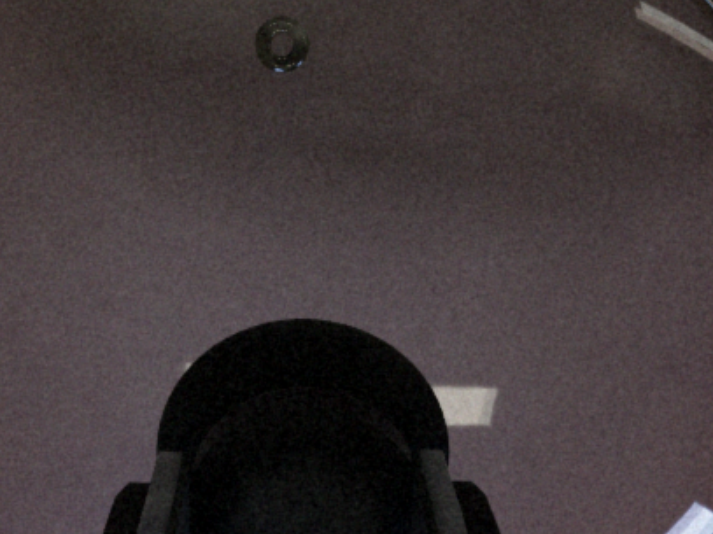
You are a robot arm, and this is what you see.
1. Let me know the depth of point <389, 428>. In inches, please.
7.7 inches
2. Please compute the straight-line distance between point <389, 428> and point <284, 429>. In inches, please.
0.8 inches
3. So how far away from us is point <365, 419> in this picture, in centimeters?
19.1 centimeters
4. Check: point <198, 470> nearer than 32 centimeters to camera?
yes
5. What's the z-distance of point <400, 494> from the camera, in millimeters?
191 millimeters
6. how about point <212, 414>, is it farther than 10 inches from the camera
no
